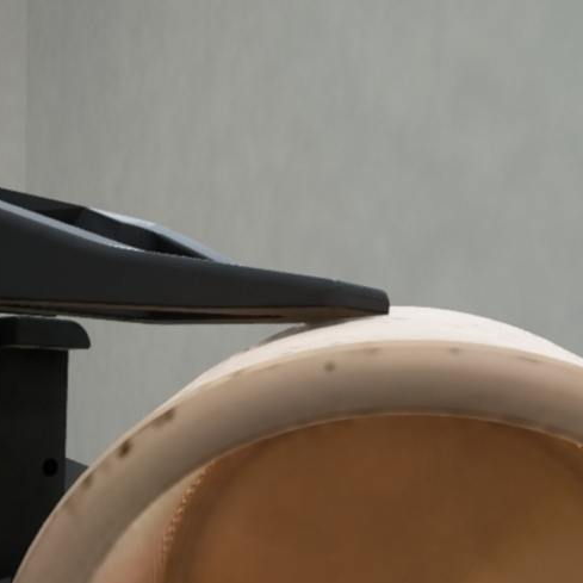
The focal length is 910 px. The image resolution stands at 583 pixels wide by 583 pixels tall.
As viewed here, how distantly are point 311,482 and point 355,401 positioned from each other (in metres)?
0.064

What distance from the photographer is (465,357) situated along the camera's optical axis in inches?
2.98

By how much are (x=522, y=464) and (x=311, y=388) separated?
0.069 metres

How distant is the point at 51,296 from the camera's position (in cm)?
12.4

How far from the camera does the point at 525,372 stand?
7.5 cm

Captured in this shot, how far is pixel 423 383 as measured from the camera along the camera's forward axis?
75 millimetres

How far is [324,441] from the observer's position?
138 mm

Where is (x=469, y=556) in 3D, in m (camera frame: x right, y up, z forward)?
(0.026, -0.039, 0.133)

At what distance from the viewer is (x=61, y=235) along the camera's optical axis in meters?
0.126

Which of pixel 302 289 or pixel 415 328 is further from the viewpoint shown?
pixel 302 289

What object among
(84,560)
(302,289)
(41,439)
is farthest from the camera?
(41,439)

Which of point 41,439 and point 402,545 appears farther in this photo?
point 41,439

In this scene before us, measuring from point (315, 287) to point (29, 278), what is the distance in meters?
0.040

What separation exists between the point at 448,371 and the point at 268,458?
0.068 metres

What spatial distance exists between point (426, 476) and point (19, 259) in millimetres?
66

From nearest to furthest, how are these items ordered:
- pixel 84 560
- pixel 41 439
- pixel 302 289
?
pixel 84 560 < pixel 302 289 < pixel 41 439

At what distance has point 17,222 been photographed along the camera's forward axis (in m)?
0.127

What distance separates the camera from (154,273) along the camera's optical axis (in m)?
0.121

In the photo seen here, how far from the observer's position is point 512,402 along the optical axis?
7.4 centimetres

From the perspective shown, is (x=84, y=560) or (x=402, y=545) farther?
(x=402, y=545)

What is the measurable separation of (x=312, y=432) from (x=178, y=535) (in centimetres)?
2.5

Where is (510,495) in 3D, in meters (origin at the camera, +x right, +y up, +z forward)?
(0.033, -0.031, 0.133)

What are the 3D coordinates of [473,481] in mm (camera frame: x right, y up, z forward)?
(27, -28, 134)
